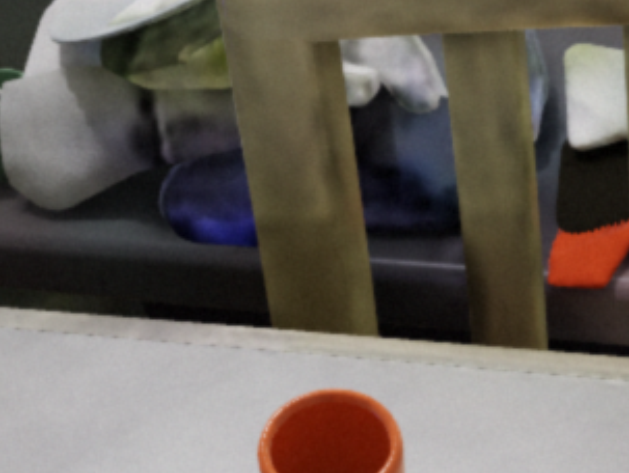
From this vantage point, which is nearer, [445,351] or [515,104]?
[445,351]

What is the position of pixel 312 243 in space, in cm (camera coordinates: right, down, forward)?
(-0.1, 0.3, 53.5)

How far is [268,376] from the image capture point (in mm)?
444

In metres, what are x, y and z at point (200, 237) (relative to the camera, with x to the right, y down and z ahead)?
(-0.078, 0.001, 1.044)

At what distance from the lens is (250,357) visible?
0.453 m

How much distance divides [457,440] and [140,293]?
0.698 metres

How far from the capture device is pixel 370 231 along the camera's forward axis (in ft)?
3.313

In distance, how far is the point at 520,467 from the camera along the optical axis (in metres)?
0.393

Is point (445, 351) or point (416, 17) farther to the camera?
point (416, 17)

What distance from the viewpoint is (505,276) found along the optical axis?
52.6 cm

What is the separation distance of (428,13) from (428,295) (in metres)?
0.502

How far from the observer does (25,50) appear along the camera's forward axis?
52.57 inches

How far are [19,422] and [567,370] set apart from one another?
0.531 ft

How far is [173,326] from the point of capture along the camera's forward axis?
47.3 centimetres

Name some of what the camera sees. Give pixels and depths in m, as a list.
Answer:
- plate (67,21): 1.101 m

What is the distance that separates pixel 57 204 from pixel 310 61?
62.3 cm

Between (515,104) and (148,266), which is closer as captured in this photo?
(515,104)

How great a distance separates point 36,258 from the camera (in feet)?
3.618
